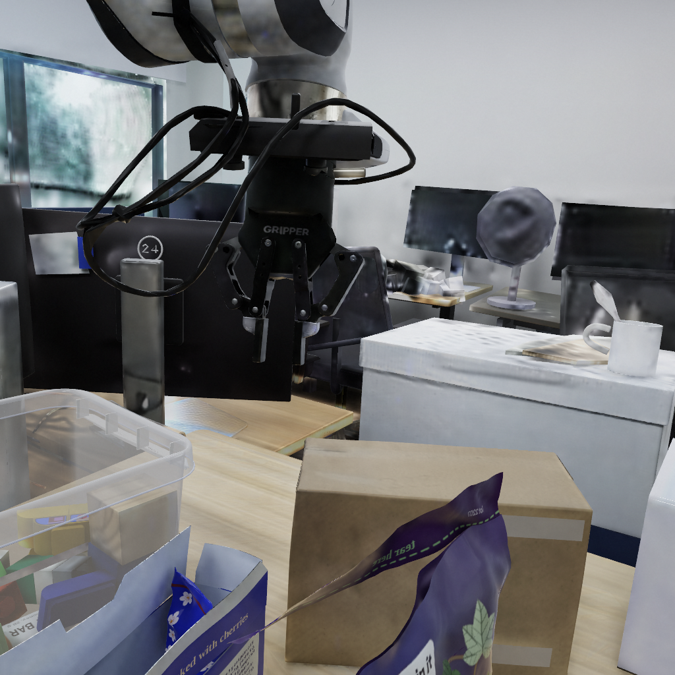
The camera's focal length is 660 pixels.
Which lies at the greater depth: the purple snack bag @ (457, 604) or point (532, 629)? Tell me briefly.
I'd go with point (532, 629).
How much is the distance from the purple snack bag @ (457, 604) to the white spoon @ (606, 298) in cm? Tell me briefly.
79.0 cm or so.
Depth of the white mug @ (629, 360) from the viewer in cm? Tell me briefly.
The depth is 98.8 cm.
